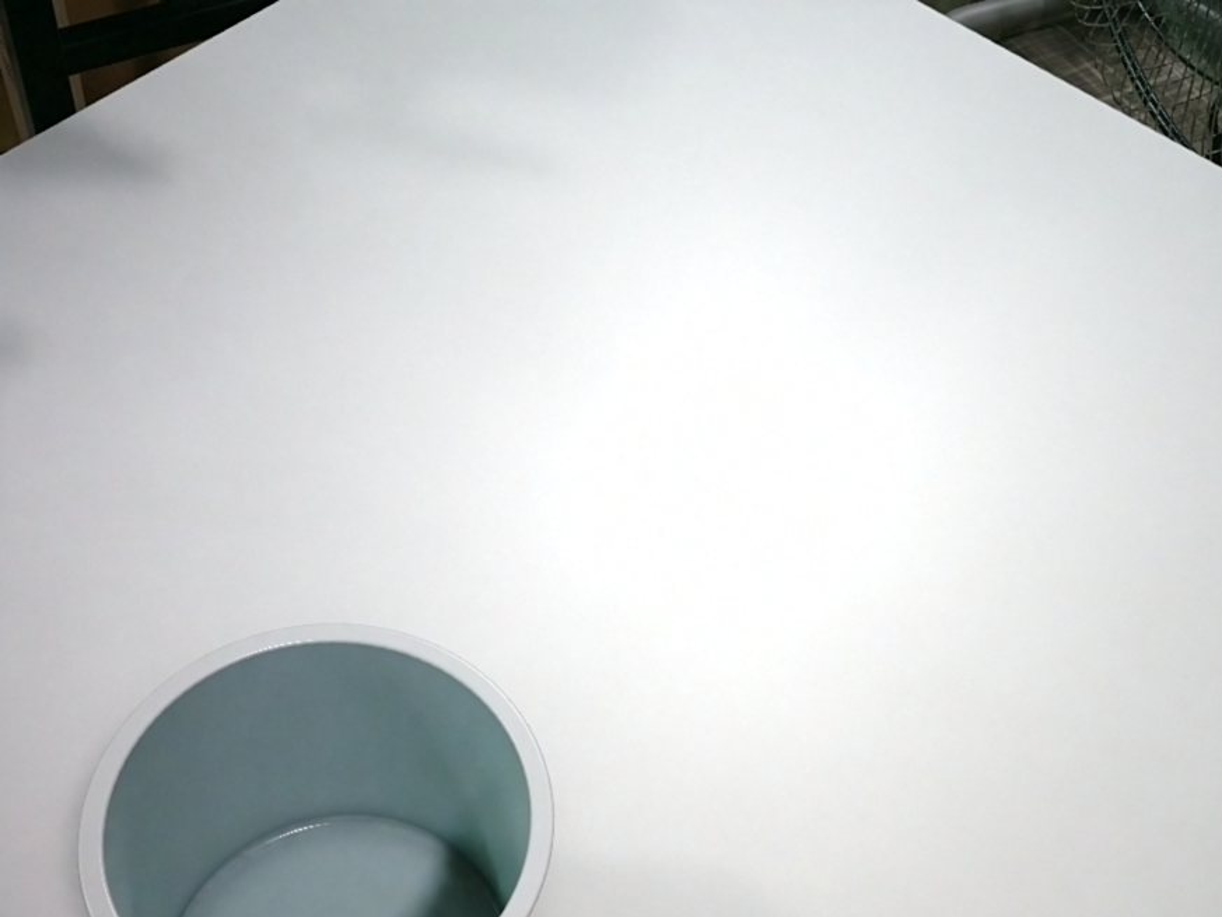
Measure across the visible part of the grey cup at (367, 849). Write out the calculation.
Real size ~ 8.6 cm
Endpoints: (77, 849), (551, 849)
Apparent size = 551 - 77 = 474 px
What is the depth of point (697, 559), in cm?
44.9
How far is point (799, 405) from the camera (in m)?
0.490
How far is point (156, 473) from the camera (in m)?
0.440
